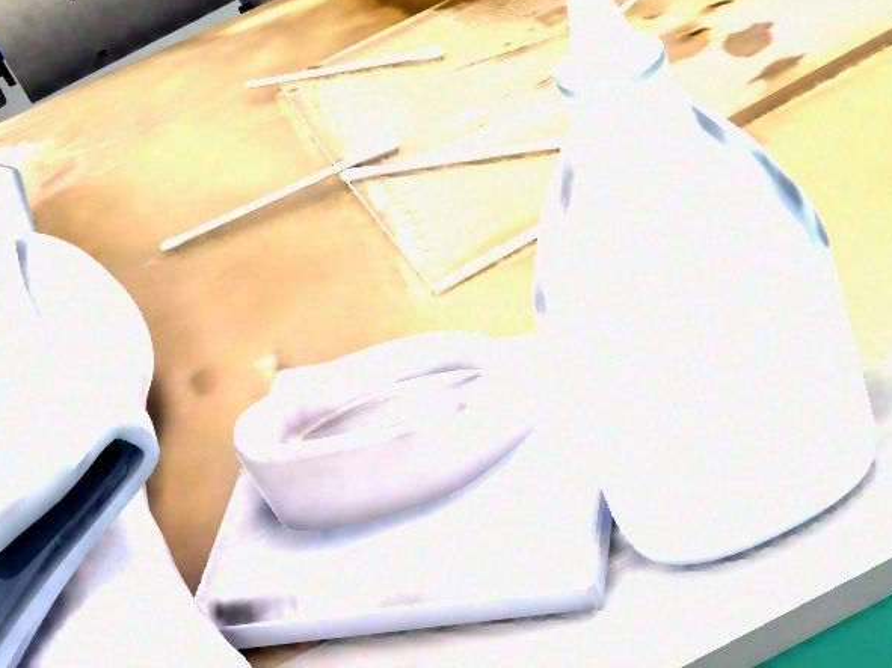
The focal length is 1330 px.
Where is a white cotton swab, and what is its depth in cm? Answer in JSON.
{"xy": [491, 154], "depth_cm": 31.0}
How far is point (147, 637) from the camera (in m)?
0.194
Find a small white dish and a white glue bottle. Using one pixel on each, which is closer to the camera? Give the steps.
Small white dish: at (427, 388), depth ≈ 22.7 cm
White glue bottle: at (699, 385), depth ≈ 17.6 cm
Compare the depths: 17.6 < 22.7
Closer: white glue bottle
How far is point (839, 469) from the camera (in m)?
0.193
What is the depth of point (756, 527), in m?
0.191
